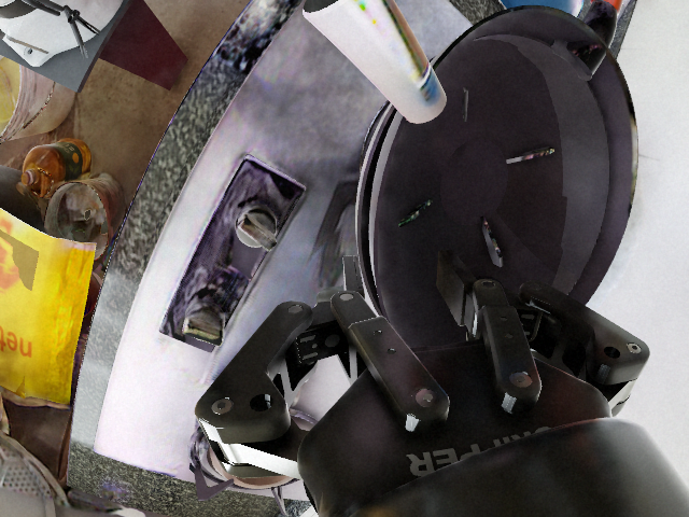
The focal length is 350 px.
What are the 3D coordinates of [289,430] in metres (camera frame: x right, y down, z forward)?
(-0.014, 0.044, 0.080)

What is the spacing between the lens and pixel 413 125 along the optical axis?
0.812 ft

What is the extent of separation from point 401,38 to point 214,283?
0.29 meters

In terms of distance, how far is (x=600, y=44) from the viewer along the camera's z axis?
7.25 inches

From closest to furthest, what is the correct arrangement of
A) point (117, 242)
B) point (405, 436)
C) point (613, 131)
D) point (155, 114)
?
point (405, 436)
point (613, 131)
point (117, 242)
point (155, 114)

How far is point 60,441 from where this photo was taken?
613 mm

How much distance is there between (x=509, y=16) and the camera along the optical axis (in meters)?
0.16

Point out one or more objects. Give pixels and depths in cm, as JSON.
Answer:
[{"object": "yellow printed sheet", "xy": [25, 327], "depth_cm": 53.5}, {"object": "dark wok", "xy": [585, 150], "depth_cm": 29.0}, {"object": "orange bottle", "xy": [65, 153], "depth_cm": 71.6}]

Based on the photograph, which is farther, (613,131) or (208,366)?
(208,366)

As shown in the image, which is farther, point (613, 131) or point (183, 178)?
point (183, 178)

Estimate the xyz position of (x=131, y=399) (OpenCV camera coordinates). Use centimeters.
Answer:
(-27.0, 17.8, 35.5)

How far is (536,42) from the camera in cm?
20.3

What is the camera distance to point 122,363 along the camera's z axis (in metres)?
0.33

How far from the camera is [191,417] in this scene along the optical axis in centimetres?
39.0

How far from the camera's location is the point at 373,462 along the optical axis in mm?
63

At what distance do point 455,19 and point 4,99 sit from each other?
3.775ft

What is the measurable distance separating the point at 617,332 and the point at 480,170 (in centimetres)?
25.4

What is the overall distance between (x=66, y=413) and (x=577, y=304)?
115.4cm
